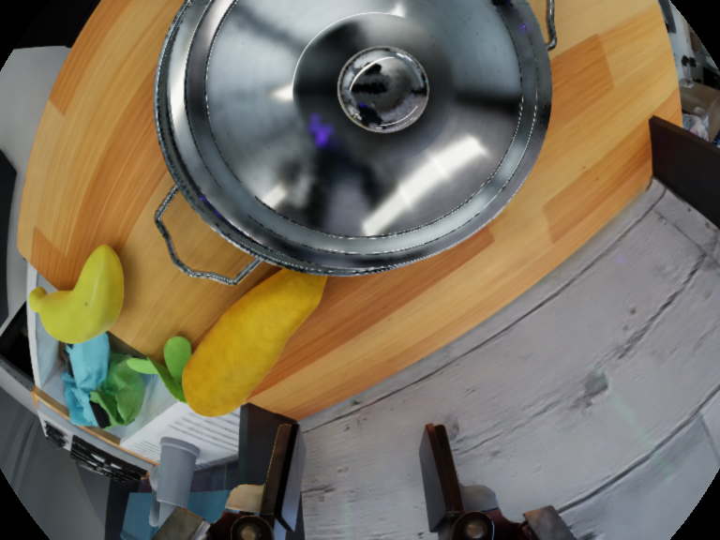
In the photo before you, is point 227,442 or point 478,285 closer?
point 478,285

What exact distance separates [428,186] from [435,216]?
0.011 meters

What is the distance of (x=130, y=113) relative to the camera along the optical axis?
0.068 m

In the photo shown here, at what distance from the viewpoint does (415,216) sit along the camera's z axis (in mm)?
77

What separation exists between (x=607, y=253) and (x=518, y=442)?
0.115 m

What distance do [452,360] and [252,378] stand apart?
112 mm

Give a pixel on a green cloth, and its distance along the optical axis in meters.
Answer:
(124, 391), 0.218 meters

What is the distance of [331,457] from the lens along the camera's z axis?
165 millimetres

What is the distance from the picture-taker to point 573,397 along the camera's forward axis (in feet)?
0.324

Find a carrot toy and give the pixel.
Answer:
(232, 356)

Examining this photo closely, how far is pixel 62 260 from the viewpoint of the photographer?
93 mm

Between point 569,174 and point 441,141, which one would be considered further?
point 569,174

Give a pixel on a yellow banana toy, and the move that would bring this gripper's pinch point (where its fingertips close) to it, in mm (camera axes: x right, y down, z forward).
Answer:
(94, 313), offset (-118, -43, -12)

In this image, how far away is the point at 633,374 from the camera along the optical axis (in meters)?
0.082

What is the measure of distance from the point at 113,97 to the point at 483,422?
0.219 m

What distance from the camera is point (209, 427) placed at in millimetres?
210

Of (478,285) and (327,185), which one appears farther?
(478,285)

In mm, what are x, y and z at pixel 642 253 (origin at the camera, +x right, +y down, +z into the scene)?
(160, -9, 103)

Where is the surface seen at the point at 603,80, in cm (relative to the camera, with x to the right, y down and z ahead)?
(11.6, -9.0, 7.7)

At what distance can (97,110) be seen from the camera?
62 millimetres
